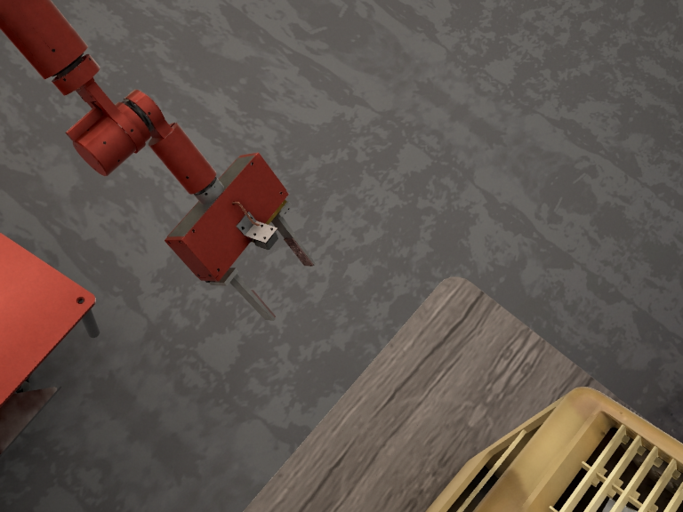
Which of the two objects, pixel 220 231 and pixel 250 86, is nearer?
pixel 220 231

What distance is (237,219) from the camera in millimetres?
900

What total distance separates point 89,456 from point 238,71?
947 millimetres

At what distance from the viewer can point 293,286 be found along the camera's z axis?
1.47 metres

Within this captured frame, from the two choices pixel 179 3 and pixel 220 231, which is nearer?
pixel 220 231

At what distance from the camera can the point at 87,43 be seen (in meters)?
1.69

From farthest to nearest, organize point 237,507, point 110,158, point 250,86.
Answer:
point 250,86
point 237,507
point 110,158

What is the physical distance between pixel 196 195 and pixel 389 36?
112.7 centimetres

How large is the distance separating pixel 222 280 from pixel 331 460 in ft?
1.08

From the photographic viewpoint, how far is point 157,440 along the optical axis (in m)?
1.29

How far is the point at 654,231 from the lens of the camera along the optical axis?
167.3 centimetres

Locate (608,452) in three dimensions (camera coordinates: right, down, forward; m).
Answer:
(0.161, 0.118, 0.425)

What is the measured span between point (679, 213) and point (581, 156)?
0.27 meters

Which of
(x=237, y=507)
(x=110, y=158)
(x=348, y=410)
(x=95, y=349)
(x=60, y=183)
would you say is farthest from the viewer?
(x=60, y=183)

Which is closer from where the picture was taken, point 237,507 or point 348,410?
point 348,410

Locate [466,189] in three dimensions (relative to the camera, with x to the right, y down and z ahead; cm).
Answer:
(29.2, -15.5, 165.2)

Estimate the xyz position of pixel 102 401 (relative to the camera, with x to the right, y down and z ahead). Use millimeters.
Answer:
(-441, 268, 1306)

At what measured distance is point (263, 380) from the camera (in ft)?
4.49

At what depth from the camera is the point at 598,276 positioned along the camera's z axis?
1595 mm

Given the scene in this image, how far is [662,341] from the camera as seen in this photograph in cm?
154.1

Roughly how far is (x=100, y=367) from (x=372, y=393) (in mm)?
823

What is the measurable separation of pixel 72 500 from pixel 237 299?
474 millimetres

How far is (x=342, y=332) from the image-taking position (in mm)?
1440
